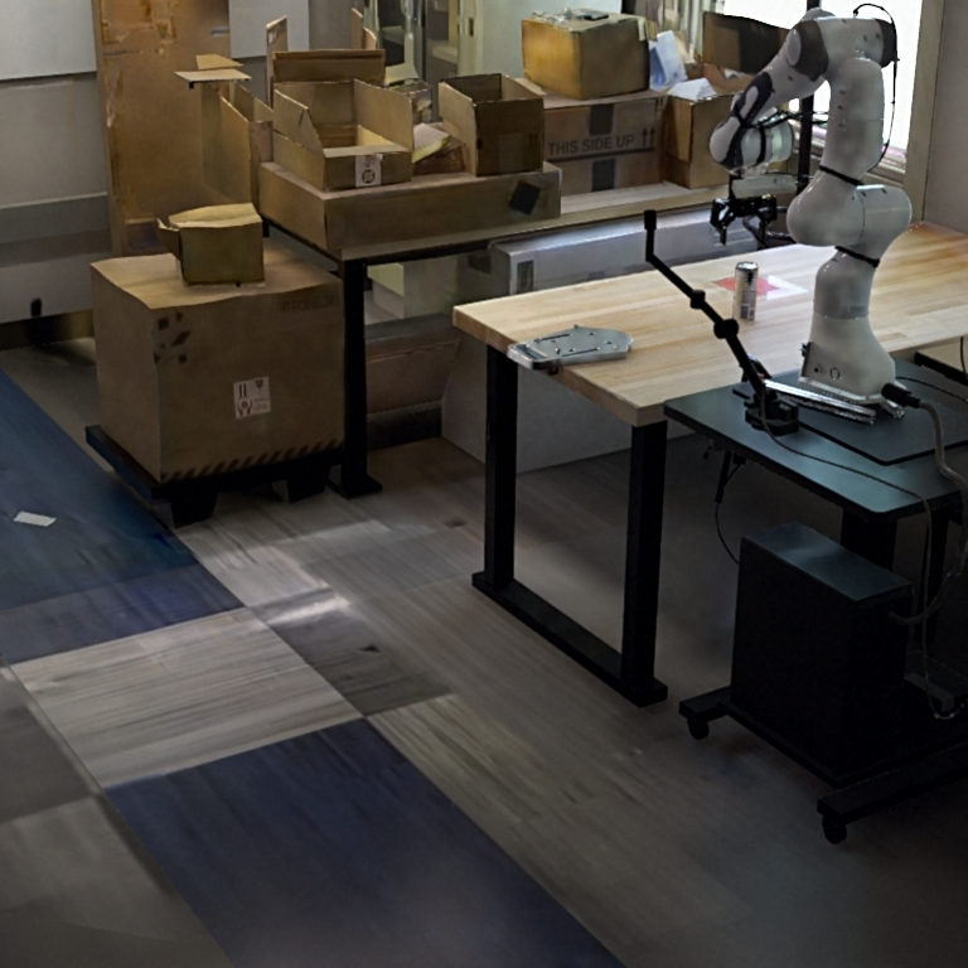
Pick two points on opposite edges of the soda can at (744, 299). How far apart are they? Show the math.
Real span ≈ 14.4 cm
Endpoints: (743, 323), (747, 260)
Span in pixels = sqrt((747 - 743)^2 + (323 - 260)^2) = 63 px
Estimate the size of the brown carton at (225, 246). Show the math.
Real span ≈ 24.2 cm
Endpoints: (169, 251), (263, 244)
Span in pixels = sqrt((263 - 169)^2 + (251 - 244)^2) = 94 px
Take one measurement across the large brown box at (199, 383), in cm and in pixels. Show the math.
Real span ≈ 67.9 cm
Endpoints: (98, 384), (343, 382)
Span in pixels = sqrt((343 - 98)^2 + (384 - 382)^2) = 245 px
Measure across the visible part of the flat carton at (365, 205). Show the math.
Real span ≈ 81.6 cm
Endpoints: (259, 206), (560, 205)
Span in pixels = sqrt((560 - 259)^2 + (206 - 205)^2) = 301 px
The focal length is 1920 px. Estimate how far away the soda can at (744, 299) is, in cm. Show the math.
Distance = focal length * real span / span in pixels = 1920 * 14.4 / 63 = 438.9 cm
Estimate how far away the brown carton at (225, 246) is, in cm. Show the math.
Distance = focal length * real span / span in pixels = 1920 * 24.2 / 94 = 494.3 cm
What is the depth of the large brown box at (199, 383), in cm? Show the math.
Distance = focal length * real span / span in pixels = 1920 * 67.9 / 245 = 532.1 cm
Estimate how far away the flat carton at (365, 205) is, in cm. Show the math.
Distance = focal length * real span / span in pixels = 1920 * 81.6 / 301 = 520.5 cm
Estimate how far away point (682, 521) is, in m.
5.186
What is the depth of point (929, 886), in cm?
365.9
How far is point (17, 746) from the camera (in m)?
4.083
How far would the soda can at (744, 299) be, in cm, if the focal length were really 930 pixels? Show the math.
Distance = focal length * real span / span in pixels = 930 * 14.4 / 63 = 212.6 cm
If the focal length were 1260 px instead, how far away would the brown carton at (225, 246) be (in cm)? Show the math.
Distance = focal length * real span / span in pixels = 1260 * 24.2 / 94 = 324.4 cm
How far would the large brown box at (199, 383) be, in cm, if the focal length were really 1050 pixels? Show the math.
Distance = focal length * real span / span in pixels = 1050 * 67.9 / 245 = 291.0 cm
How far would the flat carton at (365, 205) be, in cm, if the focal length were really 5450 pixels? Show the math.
Distance = focal length * real span / span in pixels = 5450 * 81.6 / 301 = 1477.5 cm
